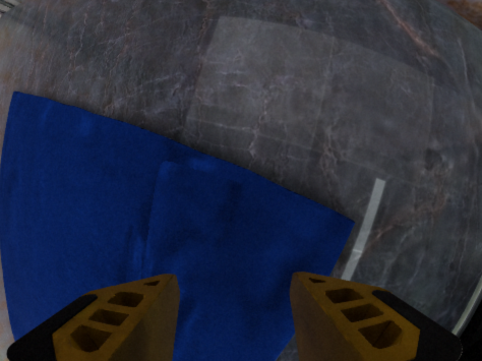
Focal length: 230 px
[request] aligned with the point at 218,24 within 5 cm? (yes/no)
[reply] No
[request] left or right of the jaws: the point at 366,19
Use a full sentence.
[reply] In this image, the point at 366,19 sits on the gripper's right.
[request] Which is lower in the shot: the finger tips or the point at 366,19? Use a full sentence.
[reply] The finger tips are lower in the shot.
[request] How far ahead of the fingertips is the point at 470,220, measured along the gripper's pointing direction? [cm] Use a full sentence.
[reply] The point at 470,220 lies ahead of the gripper tips, along the gripper axis, by 1.3 cm.
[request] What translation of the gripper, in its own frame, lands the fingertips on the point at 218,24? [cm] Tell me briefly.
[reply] Move 1.0 cm left, 12.1 cm up and 8.1 cm forward.
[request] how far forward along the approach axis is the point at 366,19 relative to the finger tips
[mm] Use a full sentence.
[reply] Looking down the gripper's axis, the fingertips are behind the point at 366,19 by 65 mm.
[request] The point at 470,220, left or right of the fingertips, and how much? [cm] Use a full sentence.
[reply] The left/right displacement of the point at 470,220 relative to the tool tip is 15.8 cm right.
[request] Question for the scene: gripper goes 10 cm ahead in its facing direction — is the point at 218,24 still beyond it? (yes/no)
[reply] No
